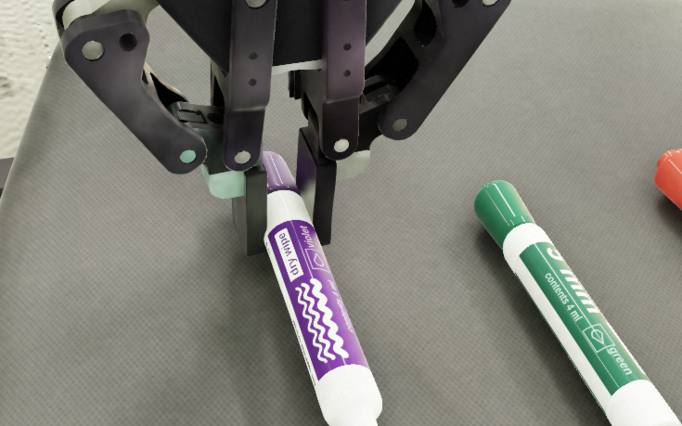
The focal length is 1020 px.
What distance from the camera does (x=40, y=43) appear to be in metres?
1.897

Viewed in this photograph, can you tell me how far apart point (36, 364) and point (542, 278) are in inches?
6.54

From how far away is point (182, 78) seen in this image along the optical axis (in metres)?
0.434

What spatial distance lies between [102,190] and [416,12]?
5.43 inches

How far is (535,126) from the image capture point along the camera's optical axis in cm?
43.6

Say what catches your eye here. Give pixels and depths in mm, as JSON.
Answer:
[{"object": "pen", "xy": [349, 414], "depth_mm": 284}]

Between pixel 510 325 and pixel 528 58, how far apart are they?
0.167m

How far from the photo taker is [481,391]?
0.323m

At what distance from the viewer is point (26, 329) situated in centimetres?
33.5

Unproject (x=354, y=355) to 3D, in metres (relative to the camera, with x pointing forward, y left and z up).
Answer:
(0.296, -0.004, -0.041)

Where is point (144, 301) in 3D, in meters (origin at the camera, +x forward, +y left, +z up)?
(0.341, 0.066, -0.030)

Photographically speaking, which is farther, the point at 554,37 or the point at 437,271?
the point at 554,37

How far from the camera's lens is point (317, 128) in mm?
327

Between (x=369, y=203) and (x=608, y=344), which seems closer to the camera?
(x=608, y=344)

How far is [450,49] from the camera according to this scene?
0.312 m

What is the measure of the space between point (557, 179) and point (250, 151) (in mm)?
148

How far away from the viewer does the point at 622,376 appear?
303 mm

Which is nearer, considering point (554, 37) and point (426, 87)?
point (426, 87)
